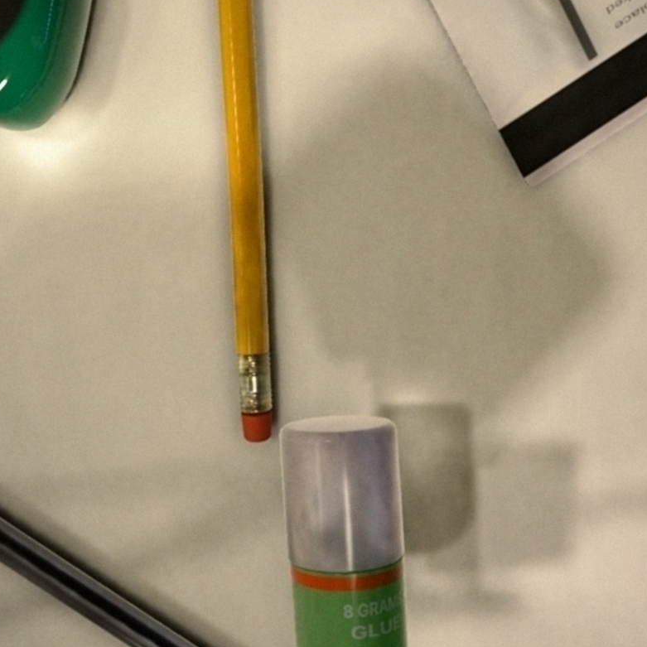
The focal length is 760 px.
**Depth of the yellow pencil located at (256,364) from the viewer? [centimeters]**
Close to 17.2 cm.

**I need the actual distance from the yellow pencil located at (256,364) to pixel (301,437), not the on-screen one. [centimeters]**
~5.1 cm

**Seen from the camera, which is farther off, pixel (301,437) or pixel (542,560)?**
Pixel (542,560) is the farther one.

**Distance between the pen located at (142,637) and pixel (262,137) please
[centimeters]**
Straight line: 12.1 cm.

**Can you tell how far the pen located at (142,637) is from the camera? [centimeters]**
Roughly 17.9 cm.

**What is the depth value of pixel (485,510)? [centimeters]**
About 18.2 cm from the camera.

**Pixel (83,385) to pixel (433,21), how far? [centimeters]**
~11.6 cm

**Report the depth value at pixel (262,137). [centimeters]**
Maybe 17.3 cm.

